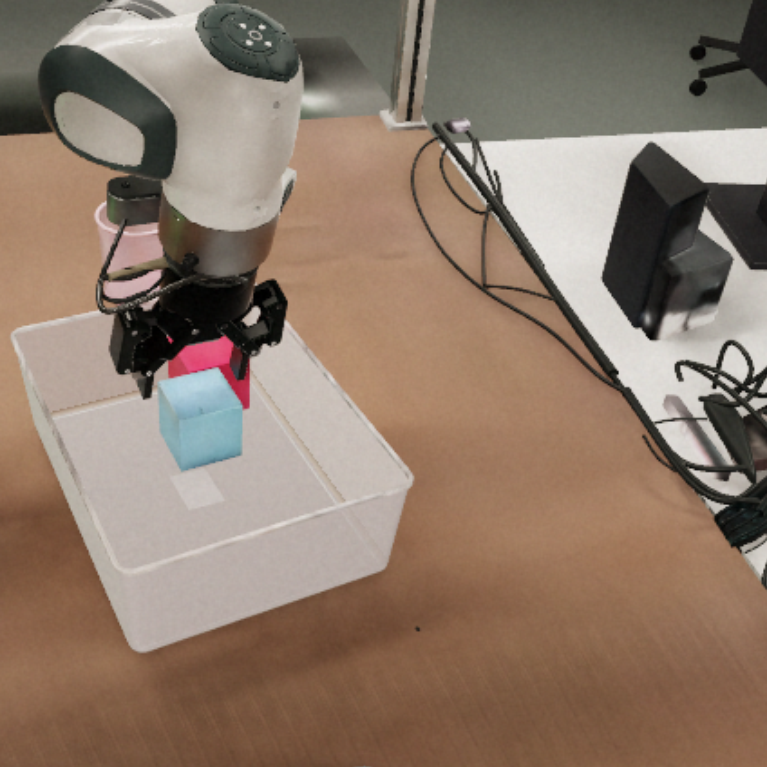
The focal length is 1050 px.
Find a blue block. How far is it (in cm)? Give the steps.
Location: (194, 426)
Opposite edges: (190, 374), (211, 462)
Size in pixels = √((211 − 190)² + (462 − 374)²) = 90 px
Physical size ≈ 8.3 cm
Distance = focal length × physical size / size in pixels = 1050 × 8.3 / 90 = 96.8 cm
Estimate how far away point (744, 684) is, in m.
0.800
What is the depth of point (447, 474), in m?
0.974
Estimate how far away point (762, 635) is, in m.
0.839
